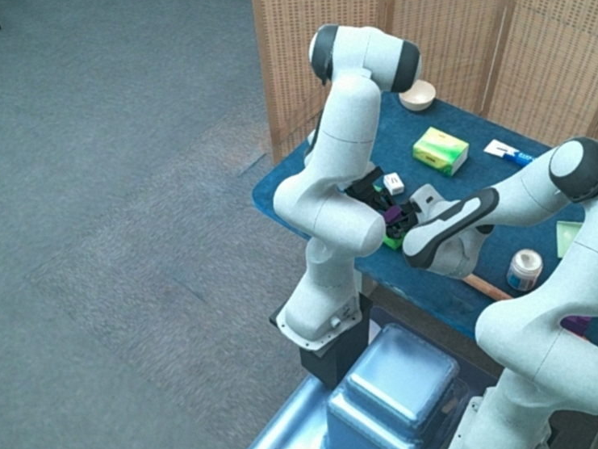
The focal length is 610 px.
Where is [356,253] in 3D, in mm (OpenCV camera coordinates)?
(116, 60, 1228)

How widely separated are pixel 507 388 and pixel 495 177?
32.16 inches

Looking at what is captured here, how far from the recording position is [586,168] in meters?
1.006

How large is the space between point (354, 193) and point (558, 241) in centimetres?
56.2

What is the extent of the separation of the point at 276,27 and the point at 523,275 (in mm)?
1410

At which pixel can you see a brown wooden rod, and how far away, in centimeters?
[479, 283], 153.0 centimeters

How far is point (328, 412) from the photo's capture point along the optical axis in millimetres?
1443

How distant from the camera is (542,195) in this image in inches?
45.83

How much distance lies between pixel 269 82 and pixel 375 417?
62.91 inches

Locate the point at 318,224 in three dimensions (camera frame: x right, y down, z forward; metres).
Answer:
(0.040, 0.001, 1.234)

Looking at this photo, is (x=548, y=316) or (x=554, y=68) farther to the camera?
(x=554, y=68)

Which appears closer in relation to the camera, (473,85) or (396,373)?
(396,373)

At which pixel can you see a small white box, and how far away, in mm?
(395, 182), 1762 mm

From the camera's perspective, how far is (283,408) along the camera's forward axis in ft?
5.732

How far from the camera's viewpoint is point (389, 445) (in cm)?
136.3

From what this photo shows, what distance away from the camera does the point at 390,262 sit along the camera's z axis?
1618 mm

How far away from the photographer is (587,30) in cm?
220.3

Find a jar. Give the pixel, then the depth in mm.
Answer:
(520, 284), 1515 mm

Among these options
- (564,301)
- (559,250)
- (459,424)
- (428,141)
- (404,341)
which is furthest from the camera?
(428,141)

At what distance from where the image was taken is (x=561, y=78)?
239.7cm
